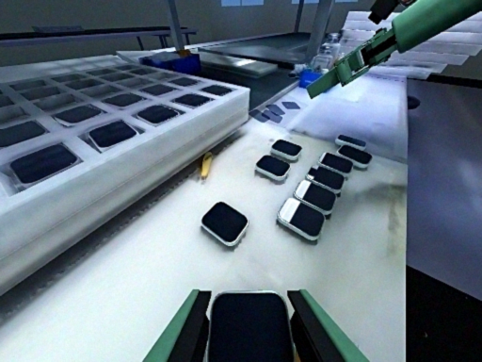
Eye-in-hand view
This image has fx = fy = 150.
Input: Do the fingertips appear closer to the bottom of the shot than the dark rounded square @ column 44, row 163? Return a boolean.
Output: true
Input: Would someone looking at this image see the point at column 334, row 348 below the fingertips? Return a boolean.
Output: true
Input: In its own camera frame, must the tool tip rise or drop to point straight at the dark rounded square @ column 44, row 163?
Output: up
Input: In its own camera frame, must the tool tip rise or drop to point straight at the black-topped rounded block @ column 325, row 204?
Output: up
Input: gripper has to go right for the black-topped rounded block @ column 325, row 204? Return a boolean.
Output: true
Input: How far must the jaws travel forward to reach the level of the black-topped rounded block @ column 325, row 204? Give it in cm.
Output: 7.6
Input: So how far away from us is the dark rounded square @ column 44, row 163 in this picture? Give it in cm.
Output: 12.1
